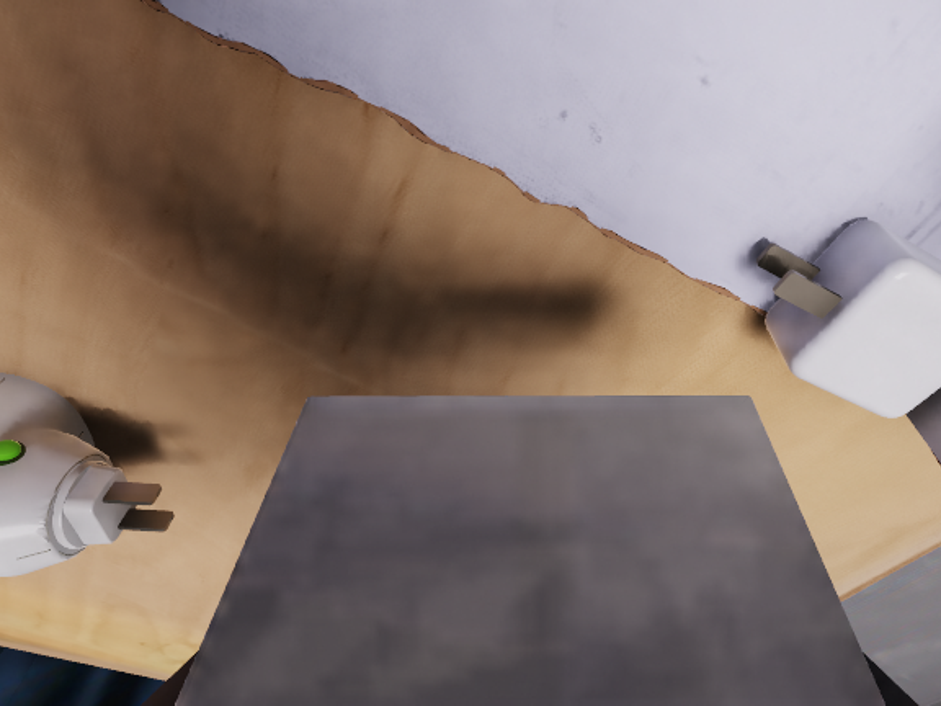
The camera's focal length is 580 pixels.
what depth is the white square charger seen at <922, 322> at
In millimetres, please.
It's 126 millimetres away.

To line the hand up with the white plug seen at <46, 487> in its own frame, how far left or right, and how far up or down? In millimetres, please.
Move 123 millimetres to the left and 27 millimetres down.

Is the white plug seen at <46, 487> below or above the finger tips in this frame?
In the frame, the white plug seen at <46, 487> is above the finger tips.

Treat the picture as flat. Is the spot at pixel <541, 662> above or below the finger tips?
In the picture, the spot at pixel <541, 662> is below the finger tips.

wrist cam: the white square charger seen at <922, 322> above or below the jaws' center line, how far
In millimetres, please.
20 millimetres up.

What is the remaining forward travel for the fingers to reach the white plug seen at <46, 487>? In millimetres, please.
59 millimetres ahead.

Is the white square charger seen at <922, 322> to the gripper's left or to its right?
Right, judging by the image.

